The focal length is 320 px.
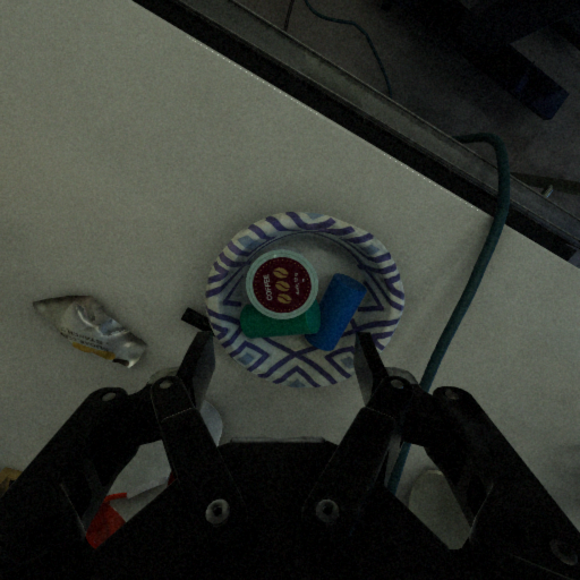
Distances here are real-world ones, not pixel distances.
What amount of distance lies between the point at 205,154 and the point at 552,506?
0.251 metres

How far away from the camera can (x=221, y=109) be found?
22.1 centimetres

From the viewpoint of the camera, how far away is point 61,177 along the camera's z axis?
0.238m

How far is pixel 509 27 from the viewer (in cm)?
71.1

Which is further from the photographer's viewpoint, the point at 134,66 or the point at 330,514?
the point at 134,66

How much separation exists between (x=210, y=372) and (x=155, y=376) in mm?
30

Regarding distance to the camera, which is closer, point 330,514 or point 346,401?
point 330,514

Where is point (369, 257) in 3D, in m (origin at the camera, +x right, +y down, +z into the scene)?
(0.058, -0.023, 0.230)

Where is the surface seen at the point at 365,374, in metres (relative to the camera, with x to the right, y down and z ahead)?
(0.033, 0.037, 0.141)

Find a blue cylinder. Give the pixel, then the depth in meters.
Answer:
[344,293], 0.243 meters

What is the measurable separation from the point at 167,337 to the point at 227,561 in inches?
9.76

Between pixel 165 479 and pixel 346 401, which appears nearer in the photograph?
pixel 165 479

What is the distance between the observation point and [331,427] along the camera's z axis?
341 millimetres

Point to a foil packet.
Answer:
(86,326)

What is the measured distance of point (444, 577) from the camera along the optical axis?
0.067 m

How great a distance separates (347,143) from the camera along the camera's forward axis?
230mm

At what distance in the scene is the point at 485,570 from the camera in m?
0.074

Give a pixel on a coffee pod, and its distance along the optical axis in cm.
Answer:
[279,297], 22.4 cm

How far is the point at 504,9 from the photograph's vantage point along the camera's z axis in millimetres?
671

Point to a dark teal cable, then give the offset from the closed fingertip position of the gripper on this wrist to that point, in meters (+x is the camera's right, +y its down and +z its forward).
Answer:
[432,372], offset (0.113, 0.037, 0.073)

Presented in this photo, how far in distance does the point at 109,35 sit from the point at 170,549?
0.273 m
